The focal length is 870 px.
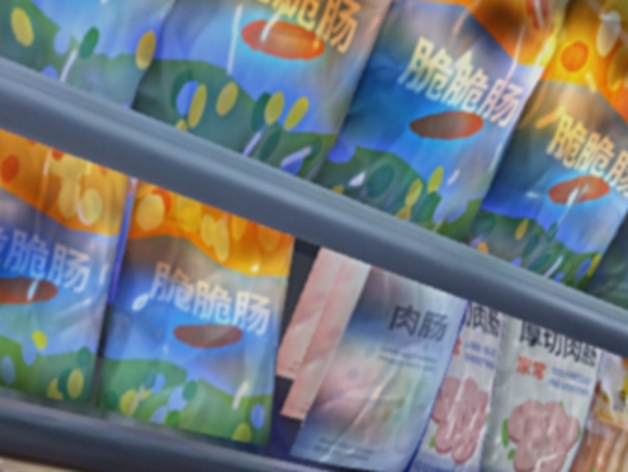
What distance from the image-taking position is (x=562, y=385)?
0.819 metres

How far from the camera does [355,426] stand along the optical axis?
2.373 feet

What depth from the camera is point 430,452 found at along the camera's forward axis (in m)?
0.773

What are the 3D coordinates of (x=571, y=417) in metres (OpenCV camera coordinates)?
(0.249, 0.176, 0.824)

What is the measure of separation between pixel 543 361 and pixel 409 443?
0.156 m

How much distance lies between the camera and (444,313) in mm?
743

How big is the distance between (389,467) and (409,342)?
11.9cm

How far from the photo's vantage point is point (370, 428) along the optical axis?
0.727 metres

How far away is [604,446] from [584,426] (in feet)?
0.099

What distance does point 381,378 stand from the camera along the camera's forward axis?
0.718 m

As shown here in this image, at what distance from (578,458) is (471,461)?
0.130 metres

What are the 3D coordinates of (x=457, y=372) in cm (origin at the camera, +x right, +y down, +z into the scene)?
(12.9, 12.2, 76.8)

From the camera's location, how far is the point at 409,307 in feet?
2.372

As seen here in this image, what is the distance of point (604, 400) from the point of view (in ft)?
2.773

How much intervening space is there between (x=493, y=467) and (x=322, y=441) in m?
0.187

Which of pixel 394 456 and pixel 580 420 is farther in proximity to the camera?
pixel 580 420

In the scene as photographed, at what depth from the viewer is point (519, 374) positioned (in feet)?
2.627

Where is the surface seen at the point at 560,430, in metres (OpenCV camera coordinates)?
(0.237, 0.187, 0.819)

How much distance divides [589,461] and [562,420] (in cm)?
6.1
